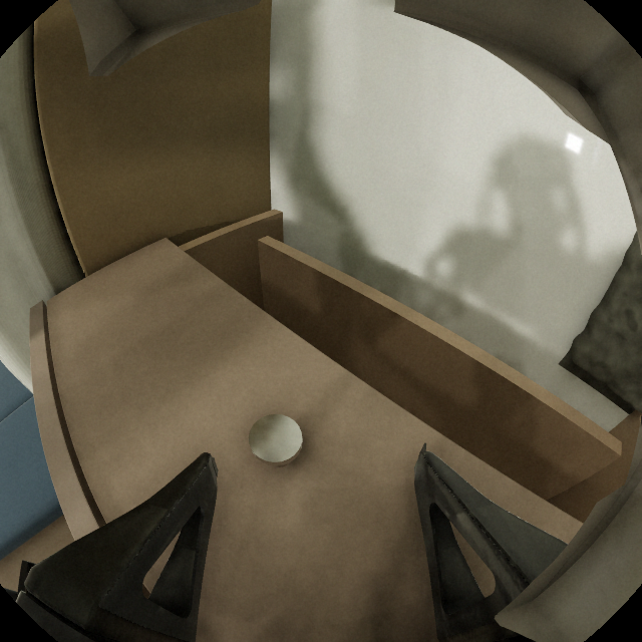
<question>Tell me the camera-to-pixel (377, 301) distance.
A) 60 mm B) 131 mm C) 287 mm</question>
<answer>C) 287 mm</answer>
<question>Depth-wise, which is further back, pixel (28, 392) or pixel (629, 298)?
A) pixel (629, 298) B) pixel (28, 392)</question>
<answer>B) pixel (28, 392)</answer>
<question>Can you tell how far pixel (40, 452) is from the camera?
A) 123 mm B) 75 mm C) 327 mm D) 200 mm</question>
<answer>C) 327 mm</answer>
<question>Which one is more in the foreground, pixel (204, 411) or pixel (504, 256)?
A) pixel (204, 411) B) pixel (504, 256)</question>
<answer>A) pixel (204, 411)</answer>
